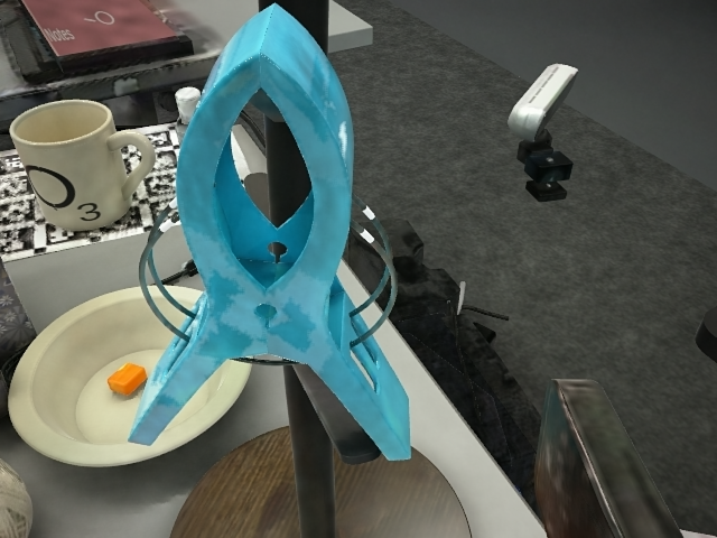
[request] What is the direct line distance between the beige mug at (75,167) and the blue peg at (229,312)? Give it in cm. Roughly is fine. Leave out the unit.
[reply] 49
[request] Would you say the blue peg at (229,312) or the small orange toy at (120,378) is farther from the camera?
[reply] small orange toy
[request] Which has more distance from the camera: the spot at pixel (269,178) or the beige mug at (75,167)?
[reply] beige mug at (75,167)
[request] From the camera, how far is the spot at pixel (102,182)? Give it in cm. Roughly is fine. Leave out the unit.
[reply] 60
[request] What's the camera depth reading for the spot at pixel (148,328)? Give it in cm. Roughly is fine. Leave out the unit.
[reply] 50
[request] I'm trying to figure out how much farther back the spot at pixel (324,464) is than the spot at pixel (629,453). Any idea? Give it in cm. Roughly is fine. Leave out the unit.
[reply] 22
